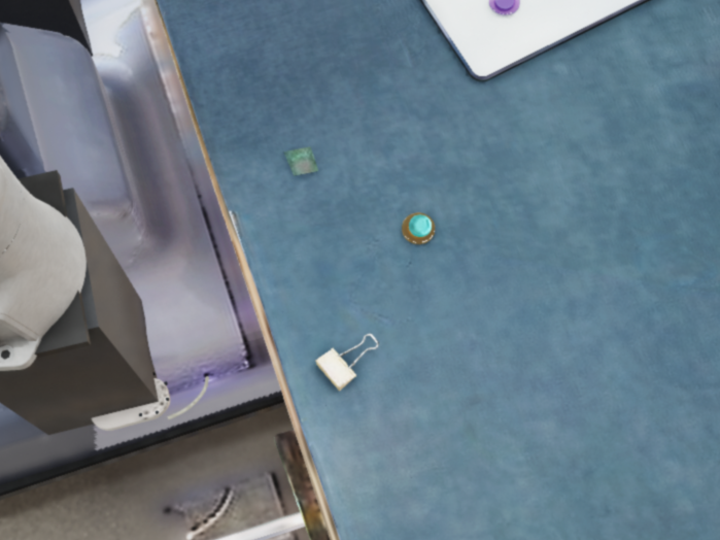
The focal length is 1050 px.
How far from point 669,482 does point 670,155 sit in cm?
30.8

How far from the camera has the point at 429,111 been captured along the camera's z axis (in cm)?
100.8

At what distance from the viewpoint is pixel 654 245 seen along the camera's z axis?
3.168ft

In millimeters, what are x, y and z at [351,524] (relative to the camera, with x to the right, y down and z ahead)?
(-7, 213, 880)

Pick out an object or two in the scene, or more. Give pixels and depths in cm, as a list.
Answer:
- pale yellow binder clip (336, 363): 91.4 cm

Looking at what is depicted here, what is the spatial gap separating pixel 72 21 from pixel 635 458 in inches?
34.94

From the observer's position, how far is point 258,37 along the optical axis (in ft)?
3.39

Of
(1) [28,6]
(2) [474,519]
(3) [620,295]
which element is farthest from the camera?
(1) [28,6]

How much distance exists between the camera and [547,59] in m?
1.03

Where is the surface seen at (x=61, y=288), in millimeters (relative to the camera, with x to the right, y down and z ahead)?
(-261, 16, 909)

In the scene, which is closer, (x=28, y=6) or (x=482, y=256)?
(x=482, y=256)

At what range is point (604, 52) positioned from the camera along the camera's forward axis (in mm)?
1032

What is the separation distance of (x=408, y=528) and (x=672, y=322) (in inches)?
11.78

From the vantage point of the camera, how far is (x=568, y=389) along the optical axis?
36.24 inches

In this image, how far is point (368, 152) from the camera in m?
0.99

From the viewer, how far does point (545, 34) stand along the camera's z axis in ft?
3.38

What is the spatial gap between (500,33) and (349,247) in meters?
0.27

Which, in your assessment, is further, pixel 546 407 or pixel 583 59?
pixel 583 59
